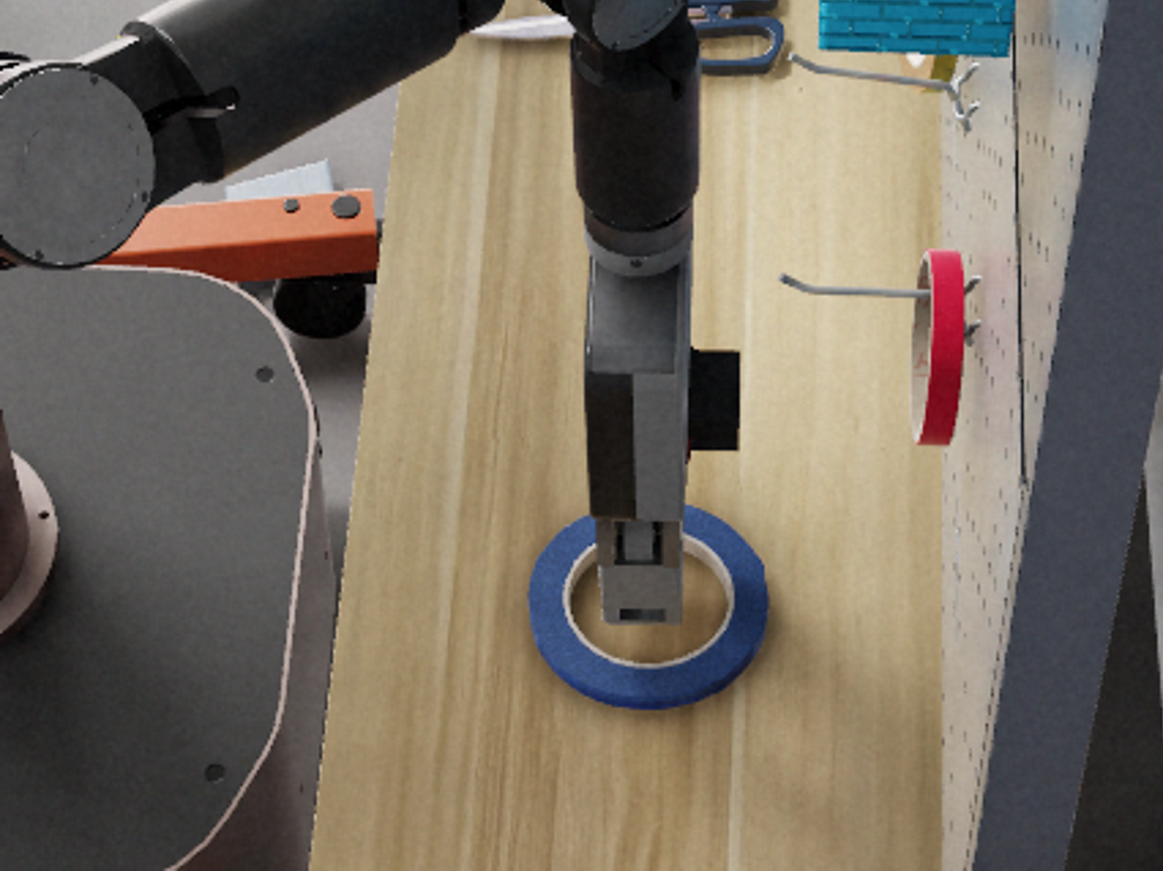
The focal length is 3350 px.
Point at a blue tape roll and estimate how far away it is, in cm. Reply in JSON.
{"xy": [547, 612], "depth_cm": 161.5}
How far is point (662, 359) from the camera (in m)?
1.37
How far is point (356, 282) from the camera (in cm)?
245.9
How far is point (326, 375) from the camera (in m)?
2.53
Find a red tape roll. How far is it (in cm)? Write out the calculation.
Location: (943, 318)
Edges: (932, 444), (941, 248)
Size in the image = √((941 - 932)² + (444 - 248)²) = 196 px
Physical size ≈ 8.6 cm
Distance from the camera = focal length × physical size / size in the image = 3350 × 8.6 / 196 = 147.0 cm
